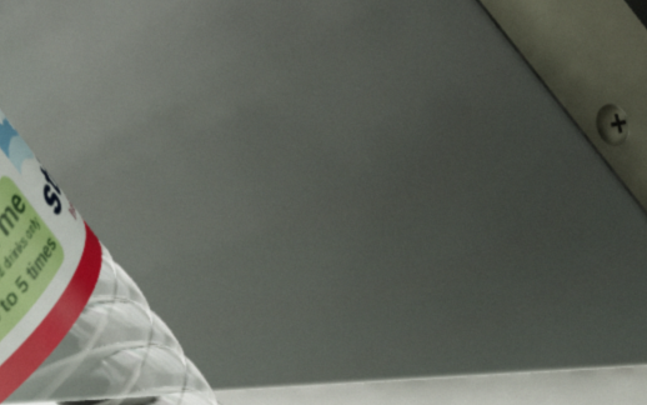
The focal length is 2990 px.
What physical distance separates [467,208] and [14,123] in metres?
0.097

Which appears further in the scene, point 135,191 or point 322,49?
point 135,191

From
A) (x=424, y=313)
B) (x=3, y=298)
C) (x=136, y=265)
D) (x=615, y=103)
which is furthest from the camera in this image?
(x=136, y=265)

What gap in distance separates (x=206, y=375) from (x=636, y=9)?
0.114 m

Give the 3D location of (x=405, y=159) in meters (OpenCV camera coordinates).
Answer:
(0.013, -0.007, 0.472)

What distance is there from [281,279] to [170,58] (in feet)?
0.161

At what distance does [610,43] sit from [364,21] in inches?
1.52

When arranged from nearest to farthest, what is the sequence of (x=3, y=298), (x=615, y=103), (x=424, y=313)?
1. (x=3, y=298)
2. (x=615, y=103)
3. (x=424, y=313)

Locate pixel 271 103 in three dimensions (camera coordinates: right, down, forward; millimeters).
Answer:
(-8, -16, 482)

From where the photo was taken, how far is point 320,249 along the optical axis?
0.503m

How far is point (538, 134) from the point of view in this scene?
450 millimetres

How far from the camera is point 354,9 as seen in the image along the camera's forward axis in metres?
0.453

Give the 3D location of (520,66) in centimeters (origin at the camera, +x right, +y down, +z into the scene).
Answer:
(2.9, -2.0, 44.1)

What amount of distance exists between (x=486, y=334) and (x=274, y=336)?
51 mm

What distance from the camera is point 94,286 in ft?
1.395

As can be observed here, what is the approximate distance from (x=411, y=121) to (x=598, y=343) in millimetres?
48

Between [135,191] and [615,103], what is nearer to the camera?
[615,103]

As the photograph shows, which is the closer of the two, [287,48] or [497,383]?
[287,48]

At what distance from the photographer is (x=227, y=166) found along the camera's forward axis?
0.501 m

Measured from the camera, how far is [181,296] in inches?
21.16

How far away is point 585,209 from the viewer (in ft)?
1.495

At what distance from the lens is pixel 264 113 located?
0.485m

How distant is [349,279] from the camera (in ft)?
1.654
